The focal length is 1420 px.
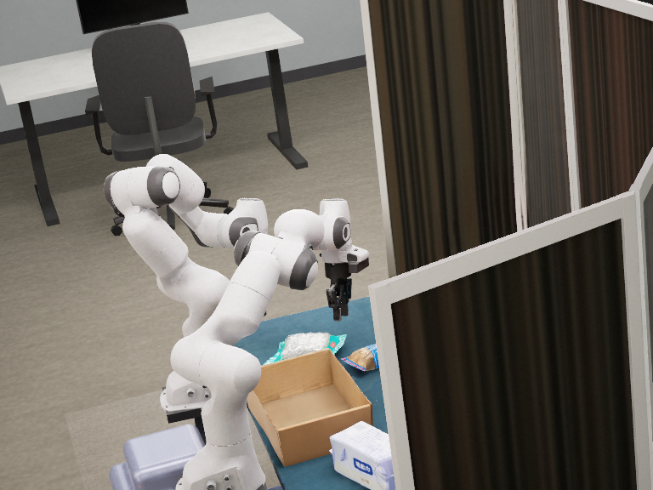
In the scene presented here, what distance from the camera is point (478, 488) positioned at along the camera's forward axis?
91.25 inches

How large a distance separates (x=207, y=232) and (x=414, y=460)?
1870 millimetres

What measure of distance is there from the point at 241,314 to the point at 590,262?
4.126 feet

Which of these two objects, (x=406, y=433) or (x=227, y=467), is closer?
(x=406, y=433)

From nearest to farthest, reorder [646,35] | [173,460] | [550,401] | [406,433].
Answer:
1. [406,433]
2. [550,401]
3. [646,35]
4. [173,460]

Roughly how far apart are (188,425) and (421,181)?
4.110 ft

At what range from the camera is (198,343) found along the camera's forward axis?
3.387m

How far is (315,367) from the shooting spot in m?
3.931

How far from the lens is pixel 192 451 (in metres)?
3.676

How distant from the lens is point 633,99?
3.538 meters

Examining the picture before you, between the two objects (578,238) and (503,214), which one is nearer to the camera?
(578,238)

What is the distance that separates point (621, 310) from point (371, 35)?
225.3 centimetres

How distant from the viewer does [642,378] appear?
2424 millimetres

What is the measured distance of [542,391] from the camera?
7.638ft

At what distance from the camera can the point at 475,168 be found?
4.500 meters

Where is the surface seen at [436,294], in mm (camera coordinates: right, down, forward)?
(168, 76, 2163)

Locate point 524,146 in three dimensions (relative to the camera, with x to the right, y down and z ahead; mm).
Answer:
(611, -303, 4376)

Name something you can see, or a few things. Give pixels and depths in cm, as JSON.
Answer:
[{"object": "blue packet", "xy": [369, 359], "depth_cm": 398.9}]
